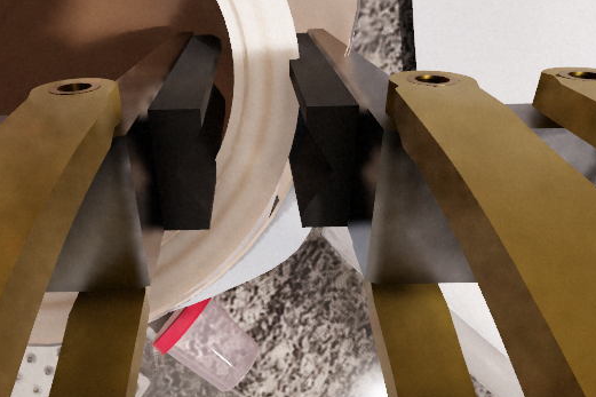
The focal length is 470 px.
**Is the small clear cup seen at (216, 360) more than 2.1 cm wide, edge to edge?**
yes

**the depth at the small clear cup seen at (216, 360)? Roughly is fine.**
Depth: 31 cm.

